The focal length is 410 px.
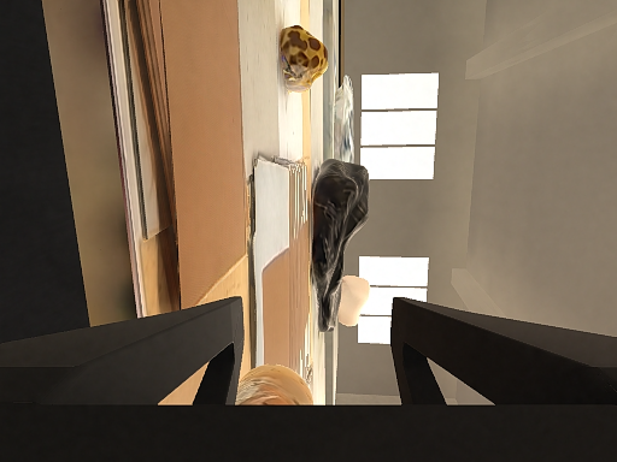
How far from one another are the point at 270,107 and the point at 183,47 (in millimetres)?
266

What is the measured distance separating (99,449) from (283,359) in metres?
0.521

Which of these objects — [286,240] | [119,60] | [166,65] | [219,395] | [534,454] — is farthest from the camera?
[286,240]

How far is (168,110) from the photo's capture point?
189mm

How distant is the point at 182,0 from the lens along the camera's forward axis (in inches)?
8.07

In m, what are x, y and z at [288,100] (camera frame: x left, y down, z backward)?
(0.030, -0.196, -0.619)

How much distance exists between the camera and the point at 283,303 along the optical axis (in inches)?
20.65

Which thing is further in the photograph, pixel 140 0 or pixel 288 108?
pixel 288 108

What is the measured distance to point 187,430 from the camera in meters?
0.032

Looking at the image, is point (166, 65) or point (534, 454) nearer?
point (534, 454)

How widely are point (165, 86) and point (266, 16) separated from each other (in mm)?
306

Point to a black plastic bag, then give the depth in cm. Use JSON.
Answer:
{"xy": [331, 229], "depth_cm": 99.5}

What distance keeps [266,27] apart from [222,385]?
43.3 cm

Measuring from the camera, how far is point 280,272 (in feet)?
1.647

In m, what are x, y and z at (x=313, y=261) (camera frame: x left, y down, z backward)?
(-0.013, 0.075, -0.999)

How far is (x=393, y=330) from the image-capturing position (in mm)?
111

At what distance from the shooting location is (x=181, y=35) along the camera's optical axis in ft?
0.670

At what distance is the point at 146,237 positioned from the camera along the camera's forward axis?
184 millimetres
